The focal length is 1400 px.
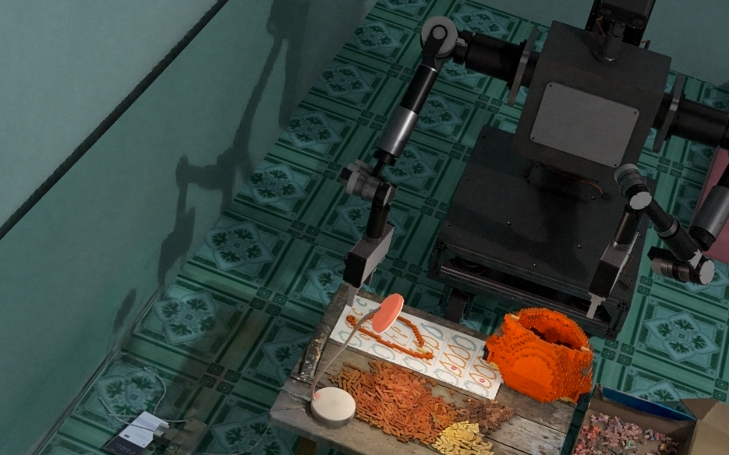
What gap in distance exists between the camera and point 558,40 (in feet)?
10.824

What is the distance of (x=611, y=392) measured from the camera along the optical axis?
3575 mm

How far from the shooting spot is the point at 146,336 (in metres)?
3.584

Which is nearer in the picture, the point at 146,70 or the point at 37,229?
the point at 37,229

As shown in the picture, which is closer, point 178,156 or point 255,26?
point 178,156

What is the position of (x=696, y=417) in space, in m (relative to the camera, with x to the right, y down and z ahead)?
(0.842, 0.481, 3.550)

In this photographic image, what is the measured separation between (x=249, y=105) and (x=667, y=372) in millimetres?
1358

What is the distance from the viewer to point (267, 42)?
12.558ft

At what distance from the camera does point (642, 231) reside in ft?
11.979

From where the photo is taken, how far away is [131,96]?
305.2 centimetres

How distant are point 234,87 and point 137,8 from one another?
2.539 ft

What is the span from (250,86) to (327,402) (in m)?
1.104

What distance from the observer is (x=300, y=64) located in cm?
432.7

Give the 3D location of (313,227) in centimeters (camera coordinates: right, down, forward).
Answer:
(-14.8, -0.1, 403.3)

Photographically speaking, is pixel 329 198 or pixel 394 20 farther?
pixel 394 20

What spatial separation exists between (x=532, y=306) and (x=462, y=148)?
102.8 centimetres

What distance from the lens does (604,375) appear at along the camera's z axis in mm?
3752
